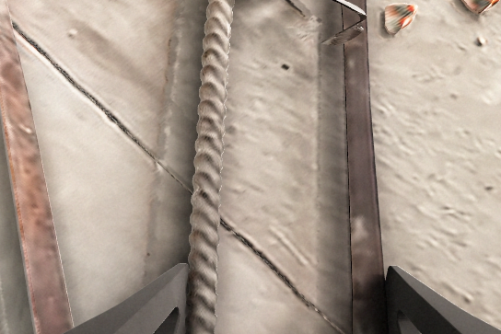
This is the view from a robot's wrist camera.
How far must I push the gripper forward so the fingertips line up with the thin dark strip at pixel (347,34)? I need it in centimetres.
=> ~5.3 cm
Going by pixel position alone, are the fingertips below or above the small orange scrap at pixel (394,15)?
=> below
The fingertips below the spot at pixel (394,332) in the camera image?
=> no
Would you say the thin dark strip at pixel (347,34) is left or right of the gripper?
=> right
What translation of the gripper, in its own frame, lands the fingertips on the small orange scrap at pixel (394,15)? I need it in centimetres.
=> 4.3 cm to the right; 7.8 cm up; 7.2 cm forward
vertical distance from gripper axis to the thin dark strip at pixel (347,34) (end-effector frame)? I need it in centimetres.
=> 7.2 cm up
